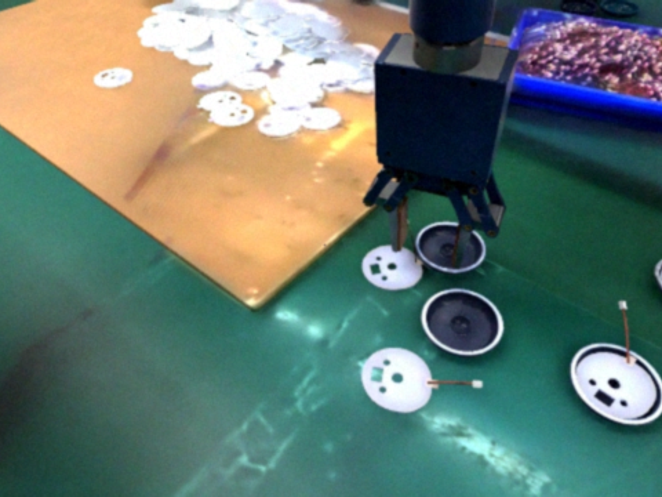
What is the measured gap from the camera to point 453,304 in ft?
1.38

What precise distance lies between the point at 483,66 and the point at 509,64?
0.02 m

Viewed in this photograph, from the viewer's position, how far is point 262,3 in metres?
0.90

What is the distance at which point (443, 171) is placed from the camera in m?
0.34

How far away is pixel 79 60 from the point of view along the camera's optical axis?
76.9 centimetres

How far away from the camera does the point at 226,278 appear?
44.7cm

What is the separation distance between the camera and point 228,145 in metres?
0.59

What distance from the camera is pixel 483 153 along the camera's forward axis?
0.31 m

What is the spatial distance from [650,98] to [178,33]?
2.263 ft

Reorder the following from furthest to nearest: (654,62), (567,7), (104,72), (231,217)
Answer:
(567,7) > (104,72) > (654,62) > (231,217)

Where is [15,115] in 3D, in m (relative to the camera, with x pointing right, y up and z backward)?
(-0.414, 0.175, -0.659)

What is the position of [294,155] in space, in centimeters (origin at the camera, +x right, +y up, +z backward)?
(-4.3, 11.0, -57.5)

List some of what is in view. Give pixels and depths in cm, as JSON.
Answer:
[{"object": "wired disc", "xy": [399, 279], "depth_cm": 44.1}, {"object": "brown wooden board", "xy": [102, 141], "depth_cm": 60.9}, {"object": "white disc", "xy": [280, 124], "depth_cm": 61.4}]

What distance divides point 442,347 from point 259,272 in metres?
0.18

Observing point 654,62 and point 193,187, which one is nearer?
point 193,187

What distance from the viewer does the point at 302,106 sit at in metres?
0.64

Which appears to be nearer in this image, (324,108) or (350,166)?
(350,166)
